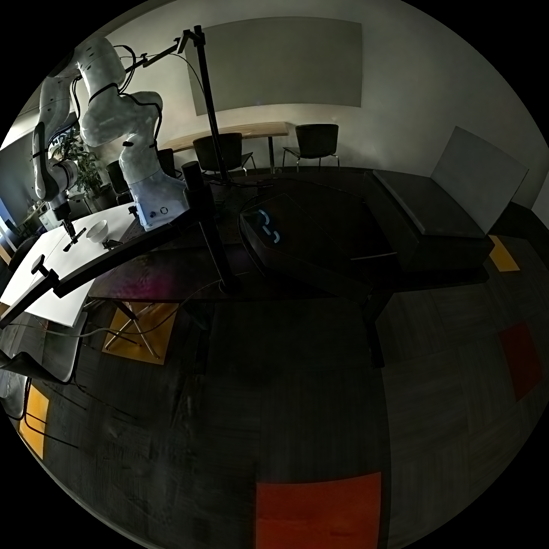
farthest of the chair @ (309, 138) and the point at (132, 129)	the chair @ (309, 138)
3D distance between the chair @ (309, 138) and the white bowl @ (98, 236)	179.3 cm
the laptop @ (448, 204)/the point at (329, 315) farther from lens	the point at (329, 315)
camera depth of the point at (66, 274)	60.2 cm
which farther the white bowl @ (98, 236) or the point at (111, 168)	the point at (111, 168)
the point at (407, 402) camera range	82.0 cm
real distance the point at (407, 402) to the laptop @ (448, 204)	100.6 cm
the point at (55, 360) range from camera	62.4 cm
